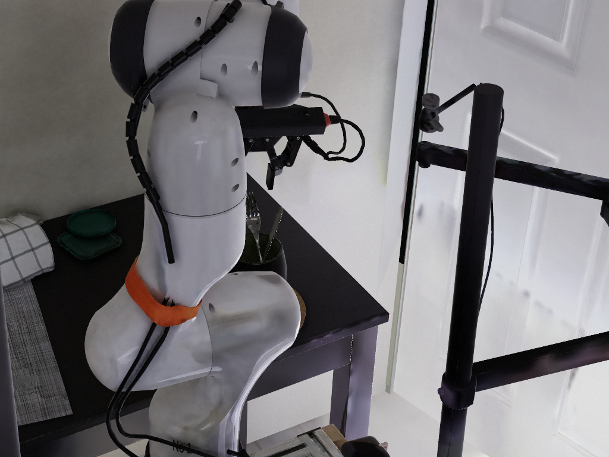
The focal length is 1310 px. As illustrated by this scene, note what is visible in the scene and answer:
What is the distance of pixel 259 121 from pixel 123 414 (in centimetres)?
48.0

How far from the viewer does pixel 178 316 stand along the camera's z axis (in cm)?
142.4

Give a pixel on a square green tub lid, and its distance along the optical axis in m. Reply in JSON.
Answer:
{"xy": [71, 241], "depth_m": 2.261}

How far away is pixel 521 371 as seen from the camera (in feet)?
4.877

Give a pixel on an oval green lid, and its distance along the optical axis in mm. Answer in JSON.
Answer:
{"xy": [90, 223], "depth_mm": 2301}

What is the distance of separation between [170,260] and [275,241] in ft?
2.336

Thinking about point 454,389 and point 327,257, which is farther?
point 327,257

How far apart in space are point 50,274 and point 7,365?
116.2cm

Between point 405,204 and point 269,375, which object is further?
point 405,204

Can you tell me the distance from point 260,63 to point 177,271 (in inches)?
9.45

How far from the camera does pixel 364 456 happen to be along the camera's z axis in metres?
1.815

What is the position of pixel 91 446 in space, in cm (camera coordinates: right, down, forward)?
(-31.8, 32.6, 196.3)

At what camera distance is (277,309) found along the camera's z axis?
1511 millimetres

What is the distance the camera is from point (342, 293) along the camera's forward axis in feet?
7.172

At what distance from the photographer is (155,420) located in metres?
1.568

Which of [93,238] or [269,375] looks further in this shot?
[93,238]

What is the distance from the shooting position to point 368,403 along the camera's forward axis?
2.265 metres

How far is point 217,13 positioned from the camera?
137.5cm

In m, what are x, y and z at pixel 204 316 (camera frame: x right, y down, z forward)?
(-0.113, 0.099, 1.475)

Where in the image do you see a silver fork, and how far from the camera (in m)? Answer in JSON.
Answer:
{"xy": [255, 228], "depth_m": 2.105}
